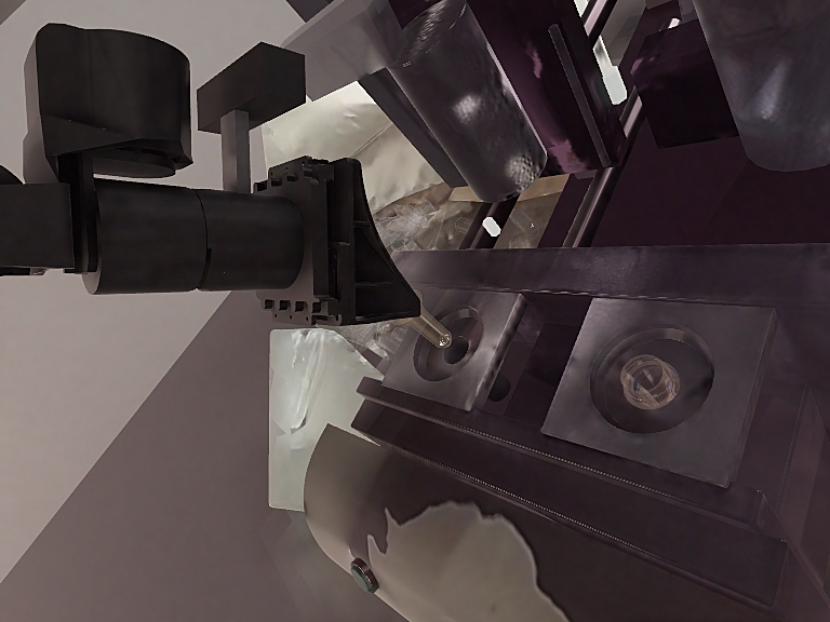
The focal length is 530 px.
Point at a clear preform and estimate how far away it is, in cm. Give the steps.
Location: (660, 384)
Edges: (650, 355), (650, 409)
Span in pixels = 409 - 355 = 54 px
Real span ≈ 3.0 cm
Distance = focal length · real span / span in pixels = 530 · 3.0 / 54 = 29.4 cm
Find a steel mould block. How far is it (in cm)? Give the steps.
Location: (726, 368)
Edges: (573, 345), (757, 400)
Span in pixels = √((757 - 573)² + (400 - 345)²) = 192 px
Real span ≈ 10.4 cm
Distance = focal length · real span / span in pixels = 530 · 10.4 / 192 = 28.7 cm
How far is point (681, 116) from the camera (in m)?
0.508
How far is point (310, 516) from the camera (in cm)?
48.2
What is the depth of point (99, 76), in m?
0.241
